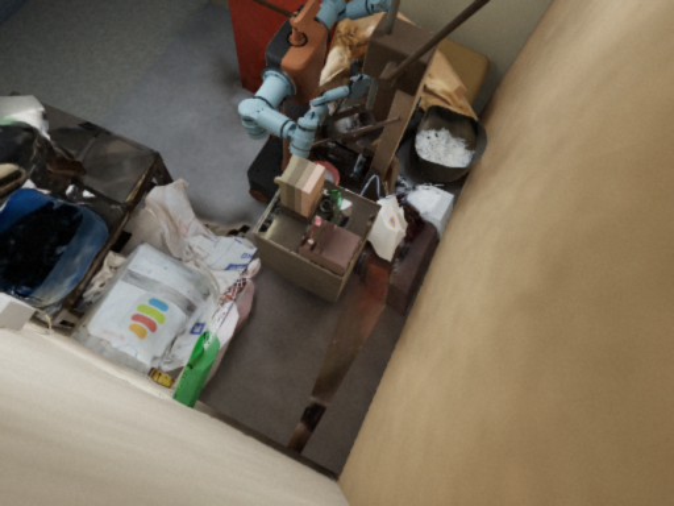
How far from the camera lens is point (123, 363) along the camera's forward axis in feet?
6.436

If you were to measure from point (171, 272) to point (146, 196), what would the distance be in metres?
0.471

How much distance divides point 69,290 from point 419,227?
1.633 meters

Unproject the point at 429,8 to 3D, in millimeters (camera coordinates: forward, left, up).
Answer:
(2726, -606, 1594)

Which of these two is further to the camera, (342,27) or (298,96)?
(342,27)

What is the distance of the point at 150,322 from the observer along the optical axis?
2.020m

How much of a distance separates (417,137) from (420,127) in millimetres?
59

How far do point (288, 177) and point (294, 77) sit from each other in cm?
58.8

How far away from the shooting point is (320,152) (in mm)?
2133

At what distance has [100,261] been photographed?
6.620 ft

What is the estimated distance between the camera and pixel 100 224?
6.240 ft

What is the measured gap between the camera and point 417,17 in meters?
2.819

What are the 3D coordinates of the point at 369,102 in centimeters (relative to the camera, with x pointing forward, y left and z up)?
(165.5, -12.8, 59.7)

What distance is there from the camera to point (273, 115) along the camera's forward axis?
1.624 m

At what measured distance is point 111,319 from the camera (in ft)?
6.501

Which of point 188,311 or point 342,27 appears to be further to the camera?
point 342,27

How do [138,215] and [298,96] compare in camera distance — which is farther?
[138,215]
